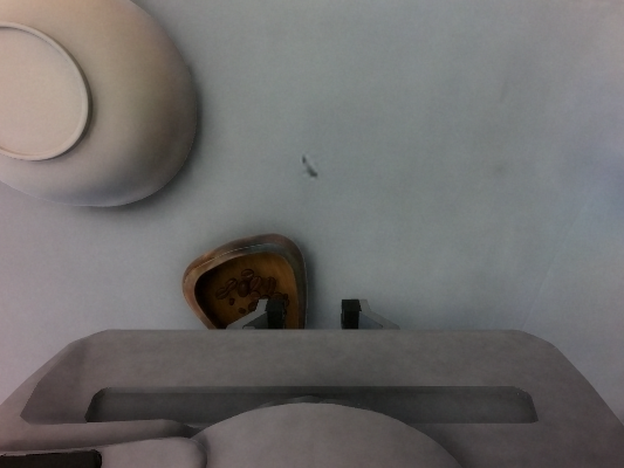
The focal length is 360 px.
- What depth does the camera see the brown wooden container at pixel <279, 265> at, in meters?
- 0.238 m
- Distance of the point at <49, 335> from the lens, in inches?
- 9.6 in
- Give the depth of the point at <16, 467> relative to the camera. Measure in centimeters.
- 7.8 cm
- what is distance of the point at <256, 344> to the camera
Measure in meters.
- 0.145 m
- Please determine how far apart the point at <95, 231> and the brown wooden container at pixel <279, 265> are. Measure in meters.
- 0.117 m
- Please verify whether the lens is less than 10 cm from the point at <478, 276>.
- no
